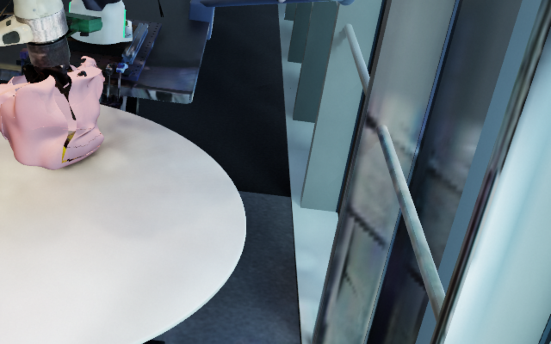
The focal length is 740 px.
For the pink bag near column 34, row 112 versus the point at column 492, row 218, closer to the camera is the point at column 492, row 218.
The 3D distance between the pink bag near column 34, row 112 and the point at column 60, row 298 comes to 0.41 m.
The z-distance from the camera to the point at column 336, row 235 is 2.43 m.
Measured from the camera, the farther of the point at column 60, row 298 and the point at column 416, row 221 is the point at column 416, row 221.
